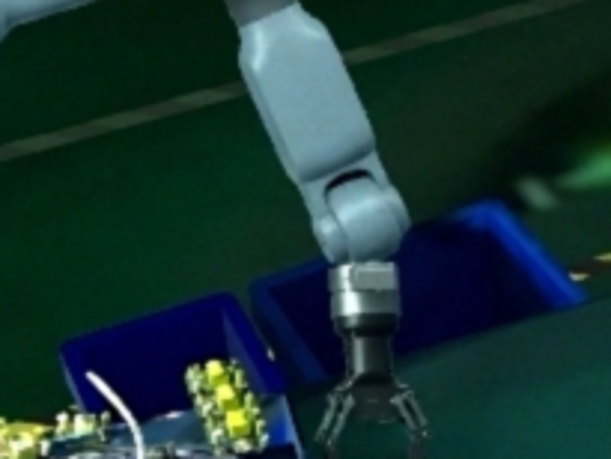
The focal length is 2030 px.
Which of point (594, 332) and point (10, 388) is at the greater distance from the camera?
Point (10, 388).

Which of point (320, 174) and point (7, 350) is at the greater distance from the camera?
Point (7, 350).

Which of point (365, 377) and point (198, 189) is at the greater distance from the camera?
Point (198, 189).

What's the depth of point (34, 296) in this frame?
About 3.7 metres.

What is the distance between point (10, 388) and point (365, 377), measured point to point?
About 1.5 metres.

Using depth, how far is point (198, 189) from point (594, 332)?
About 1.6 metres.

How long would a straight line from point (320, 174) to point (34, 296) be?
About 1.6 metres.

